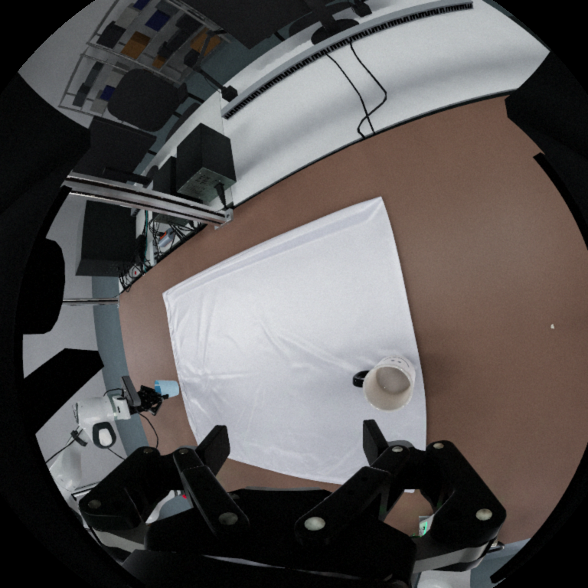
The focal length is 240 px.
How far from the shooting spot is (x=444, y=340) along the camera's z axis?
1.373 ft

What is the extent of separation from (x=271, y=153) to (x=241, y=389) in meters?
0.733

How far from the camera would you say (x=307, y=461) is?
581 mm

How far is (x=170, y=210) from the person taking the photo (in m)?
0.574

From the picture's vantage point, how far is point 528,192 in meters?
0.304

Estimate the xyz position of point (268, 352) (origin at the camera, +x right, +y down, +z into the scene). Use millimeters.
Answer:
(-70, 159, 649)

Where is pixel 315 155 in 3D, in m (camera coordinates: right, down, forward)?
(0.057, -0.373, 0.584)

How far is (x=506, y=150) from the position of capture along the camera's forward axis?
1.042ft

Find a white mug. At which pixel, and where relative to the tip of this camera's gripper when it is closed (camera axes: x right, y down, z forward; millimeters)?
(382, 387), offset (188, 107, 328)

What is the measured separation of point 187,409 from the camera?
889 mm

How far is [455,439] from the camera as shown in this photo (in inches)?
15.23

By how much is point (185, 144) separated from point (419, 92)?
0.746 metres

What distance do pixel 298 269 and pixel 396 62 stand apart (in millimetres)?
690

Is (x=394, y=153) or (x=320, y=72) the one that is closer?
(x=394, y=153)

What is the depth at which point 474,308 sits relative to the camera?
38.6 cm

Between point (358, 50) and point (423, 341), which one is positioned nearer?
point (423, 341)

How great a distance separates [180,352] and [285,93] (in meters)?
1.040

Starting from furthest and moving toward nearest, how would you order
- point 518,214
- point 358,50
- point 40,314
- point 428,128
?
point 358,50 > point 428,128 > point 518,214 > point 40,314
